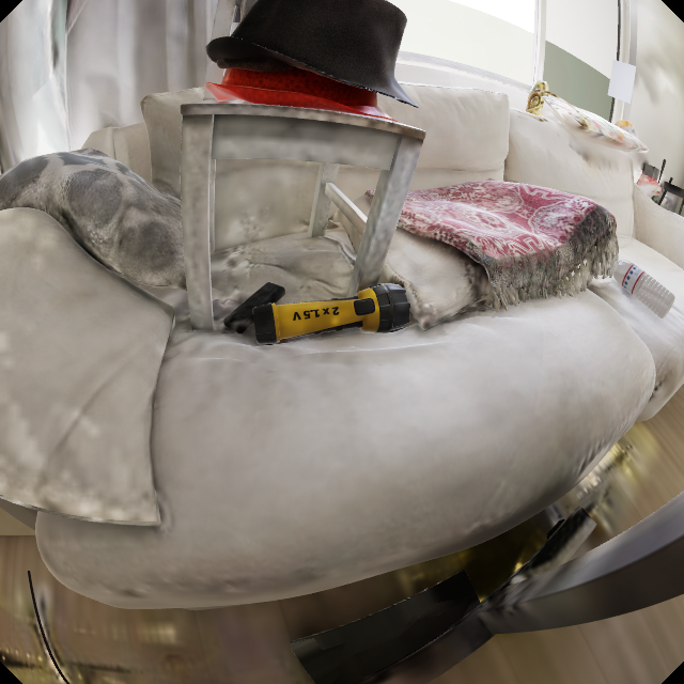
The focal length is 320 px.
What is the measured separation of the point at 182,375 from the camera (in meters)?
0.290

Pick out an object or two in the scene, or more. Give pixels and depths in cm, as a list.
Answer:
- remote control (242, 317): 41.4 cm
- black hat (307, 39): 21.6 cm
- clear plastic bottle (635, 277): 50.7 cm
- small white chair (399, 148): 31.4 cm
- red patterned folded cloth (525, 246): 42.1 cm

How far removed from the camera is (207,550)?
0.196 metres

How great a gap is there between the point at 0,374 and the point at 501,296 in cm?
54.5

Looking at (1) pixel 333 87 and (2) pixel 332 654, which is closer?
(1) pixel 333 87

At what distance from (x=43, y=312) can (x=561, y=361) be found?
0.538 metres

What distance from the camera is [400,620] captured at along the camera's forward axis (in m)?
0.398

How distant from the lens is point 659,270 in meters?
0.666

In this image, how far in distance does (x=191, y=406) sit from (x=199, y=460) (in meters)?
0.050

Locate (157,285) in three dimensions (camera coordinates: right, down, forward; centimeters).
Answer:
(-24.0, -7.3, 36.9)

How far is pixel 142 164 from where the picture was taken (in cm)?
62.9

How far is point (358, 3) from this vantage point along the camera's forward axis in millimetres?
195

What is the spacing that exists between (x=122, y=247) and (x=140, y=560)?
1.163 ft

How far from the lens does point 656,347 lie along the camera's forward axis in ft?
1.395

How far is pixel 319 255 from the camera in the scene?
1.821 feet

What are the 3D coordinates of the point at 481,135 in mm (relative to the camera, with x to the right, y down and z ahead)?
(364, -539, 666)

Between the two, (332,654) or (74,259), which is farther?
(332,654)

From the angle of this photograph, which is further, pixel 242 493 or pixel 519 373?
pixel 519 373
